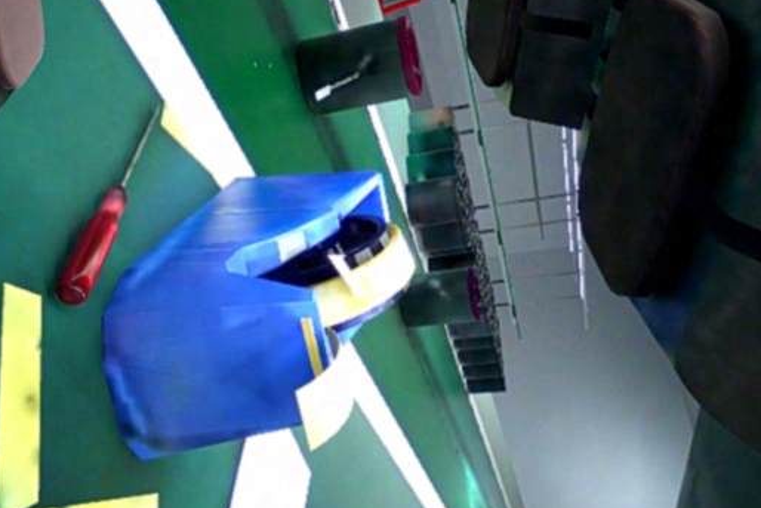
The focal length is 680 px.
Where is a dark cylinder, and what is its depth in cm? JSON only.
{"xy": [421, 194], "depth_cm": 113.7}
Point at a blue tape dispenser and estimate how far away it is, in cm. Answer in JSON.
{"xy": [168, 338], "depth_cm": 26.8}
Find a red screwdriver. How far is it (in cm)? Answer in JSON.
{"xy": [110, 208], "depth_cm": 27.9}
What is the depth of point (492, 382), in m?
1.595
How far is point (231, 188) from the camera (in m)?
0.408
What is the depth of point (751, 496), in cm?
135.5
